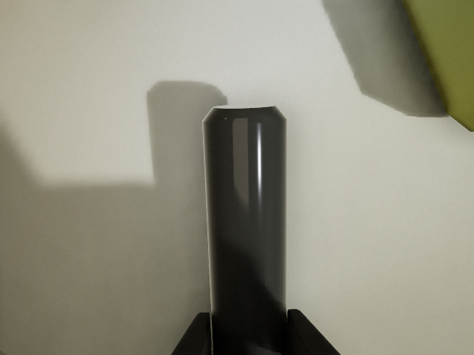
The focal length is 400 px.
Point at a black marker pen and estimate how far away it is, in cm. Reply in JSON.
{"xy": [254, 213], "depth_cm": 8.7}
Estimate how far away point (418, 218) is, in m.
0.12
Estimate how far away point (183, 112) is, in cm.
11.5
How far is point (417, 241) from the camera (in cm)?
12.4
